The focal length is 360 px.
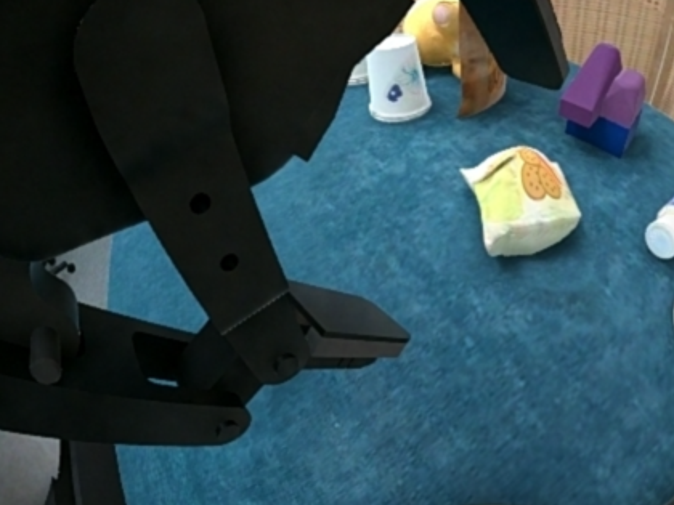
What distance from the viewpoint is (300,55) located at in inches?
1.64

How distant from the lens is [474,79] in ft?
1.102

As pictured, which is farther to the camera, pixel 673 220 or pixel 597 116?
pixel 597 116

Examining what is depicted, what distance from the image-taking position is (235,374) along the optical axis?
0.067 m

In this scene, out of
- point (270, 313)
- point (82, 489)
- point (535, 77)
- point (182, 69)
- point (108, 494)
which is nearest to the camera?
point (182, 69)

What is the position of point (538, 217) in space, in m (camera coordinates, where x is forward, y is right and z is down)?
(0.227, 0.141, -0.027)

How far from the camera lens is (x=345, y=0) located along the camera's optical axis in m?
0.040

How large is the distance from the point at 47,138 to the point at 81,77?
1.1cm

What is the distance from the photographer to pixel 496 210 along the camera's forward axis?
0.240 metres

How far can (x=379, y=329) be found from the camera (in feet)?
0.295

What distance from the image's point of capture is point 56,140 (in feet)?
0.097

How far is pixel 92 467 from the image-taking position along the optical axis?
24.9 centimetres

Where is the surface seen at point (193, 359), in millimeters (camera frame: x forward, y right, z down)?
(71, -31, 22)

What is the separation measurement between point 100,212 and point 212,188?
1.4 cm

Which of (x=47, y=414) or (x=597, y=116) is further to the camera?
(x=597, y=116)

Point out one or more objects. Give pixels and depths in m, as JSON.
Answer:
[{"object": "snack bag", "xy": [507, 197], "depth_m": 0.243}, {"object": "white paper cup", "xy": [397, 101], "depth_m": 0.379}]

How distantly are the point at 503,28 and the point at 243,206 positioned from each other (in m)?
0.082

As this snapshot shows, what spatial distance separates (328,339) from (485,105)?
0.394 metres
